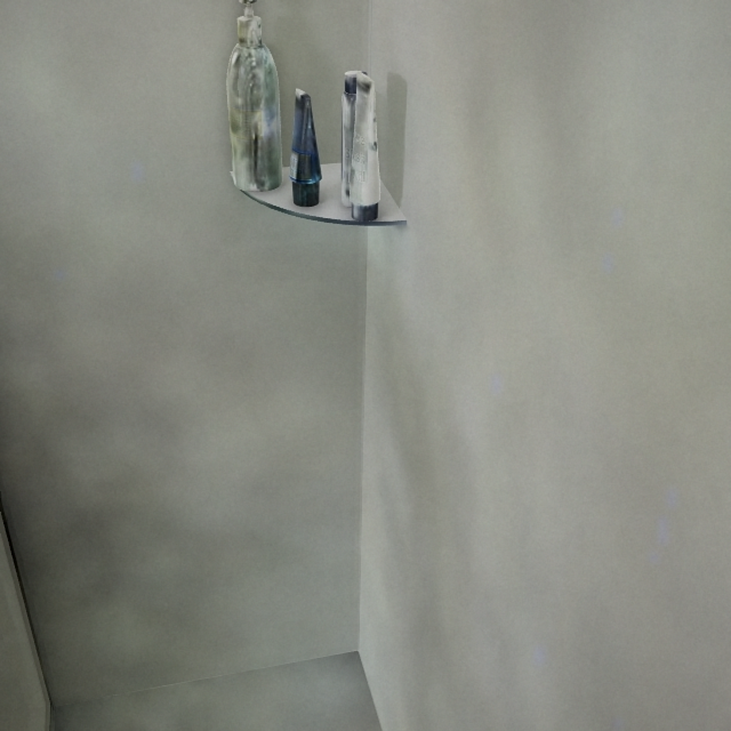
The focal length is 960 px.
Between the pump bottle at column 249, row 129 and the dark blue container at column 305, row 197, what's the distance? (in meters) Number only.
=> 0.13
Between point column 272, row 406 and point column 222, row 596, what's the distance? (in meters) Number only.
=> 0.51
Between point column 493, row 280 and point column 257, row 94, what's the distance? (in meters) Number only.
=> 0.53
Between point column 351, row 721 and point column 225, row 506, what's the distance? (in meters) Number only.
=> 0.59
Point column 136, row 554 and the pump bottle at column 249, row 129: which of them is farther from the lens?
=> point column 136, row 554
Please identify which of the dark blue container at column 305, row 197 and point column 272, row 406 is nearest the camera.
=> dark blue container at column 305, row 197
Work out how far point column 222, row 596 is from the camera's viewpoint. (in meters) Number only.
=> 2.08
